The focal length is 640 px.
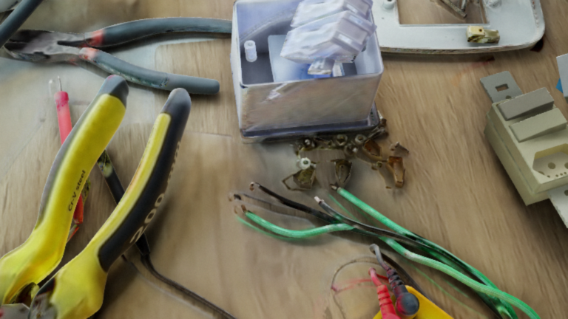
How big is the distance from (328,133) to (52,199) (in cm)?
16.3

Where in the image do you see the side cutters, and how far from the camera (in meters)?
[49, 52], 0.428 meters

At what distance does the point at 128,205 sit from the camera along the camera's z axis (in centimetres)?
34.0

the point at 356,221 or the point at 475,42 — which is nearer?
the point at 356,221

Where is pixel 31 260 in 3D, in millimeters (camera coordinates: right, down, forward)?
(-130, 52, 331)

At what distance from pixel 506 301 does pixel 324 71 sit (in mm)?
153

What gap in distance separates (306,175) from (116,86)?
0.408 feet

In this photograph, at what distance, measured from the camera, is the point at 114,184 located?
37.4 cm

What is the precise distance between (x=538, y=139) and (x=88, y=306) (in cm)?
25.6

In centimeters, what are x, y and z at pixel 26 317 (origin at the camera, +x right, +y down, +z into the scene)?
(-13.0, 7.9, 32.3)

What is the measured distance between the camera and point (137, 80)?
1.359 feet

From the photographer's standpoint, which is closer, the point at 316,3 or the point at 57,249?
the point at 57,249

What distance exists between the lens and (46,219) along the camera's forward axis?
34.0cm

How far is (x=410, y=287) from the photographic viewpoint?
31.8 centimetres

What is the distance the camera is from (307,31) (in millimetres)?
354

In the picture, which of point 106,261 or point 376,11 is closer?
point 106,261

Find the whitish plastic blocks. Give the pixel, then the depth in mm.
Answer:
(342,35), 343 mm

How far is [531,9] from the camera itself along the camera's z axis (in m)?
0.44

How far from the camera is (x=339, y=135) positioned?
1.286 feet

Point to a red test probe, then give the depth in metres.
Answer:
[63, 115], 0.401 metres
